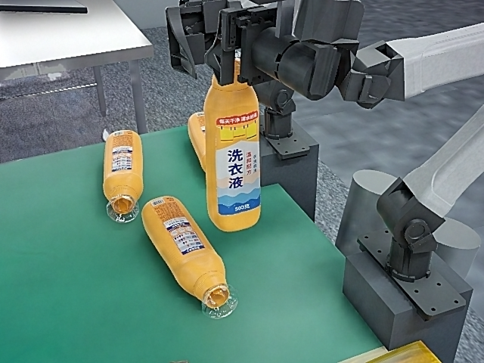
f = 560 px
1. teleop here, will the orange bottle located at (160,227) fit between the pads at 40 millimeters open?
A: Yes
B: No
B
